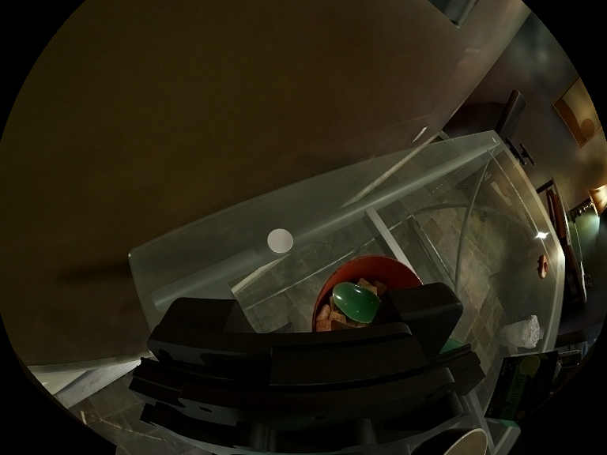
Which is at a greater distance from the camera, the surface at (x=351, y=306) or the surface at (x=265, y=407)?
The surface at (x=351, y=306)

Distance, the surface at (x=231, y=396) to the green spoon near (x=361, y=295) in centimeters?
18.4cm

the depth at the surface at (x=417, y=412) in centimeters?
3.0cm

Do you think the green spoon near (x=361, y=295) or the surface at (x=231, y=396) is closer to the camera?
The surface at (x=231, y=396)

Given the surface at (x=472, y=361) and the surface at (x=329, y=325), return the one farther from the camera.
The surface at (x=329, y=325)

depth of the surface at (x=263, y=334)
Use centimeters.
3.9cm

